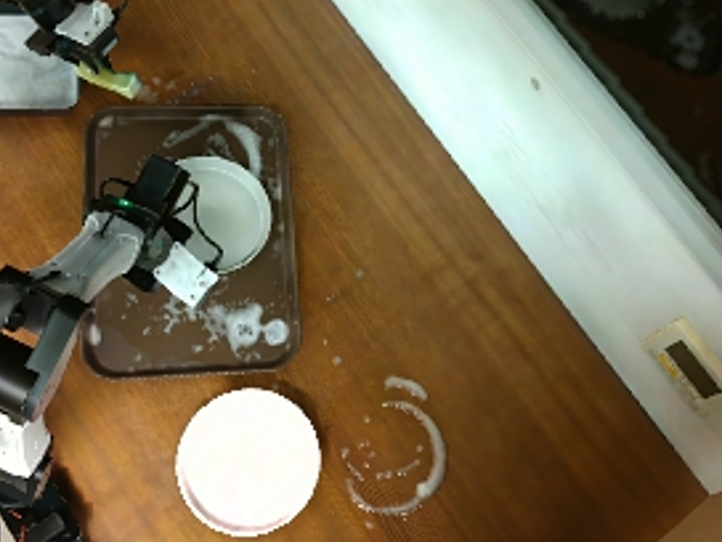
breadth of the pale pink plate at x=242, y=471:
0.18 m
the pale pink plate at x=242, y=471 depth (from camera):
1.38 m
